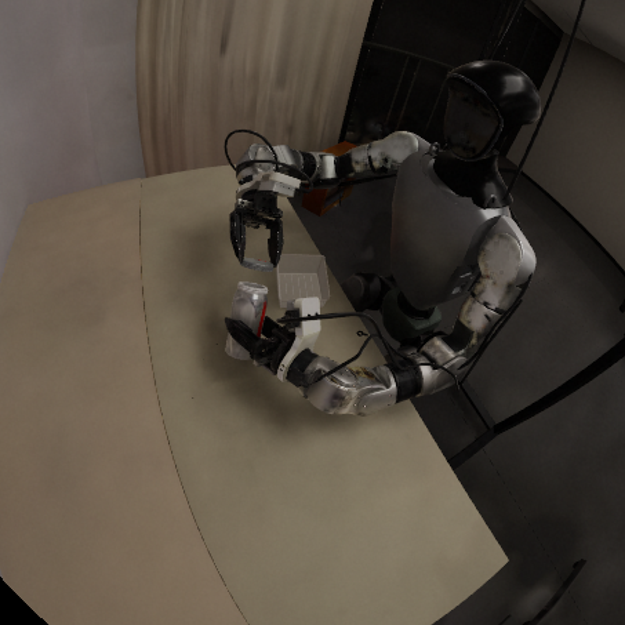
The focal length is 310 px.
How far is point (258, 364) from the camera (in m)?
0.386
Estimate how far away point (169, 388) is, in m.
0.425
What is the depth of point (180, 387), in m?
0.432
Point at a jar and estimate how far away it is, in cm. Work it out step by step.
Location: (244, 306)
Endpoints: (232, 304), (266, 312)
Apparent size = √((266 - 232)² + (312 - 304)²) = 35 px
Actual size ≈ 5.0 cm
Depth = focal length · actual size / apparent size = 310 · 5.0 / 35 = 44.3 cm
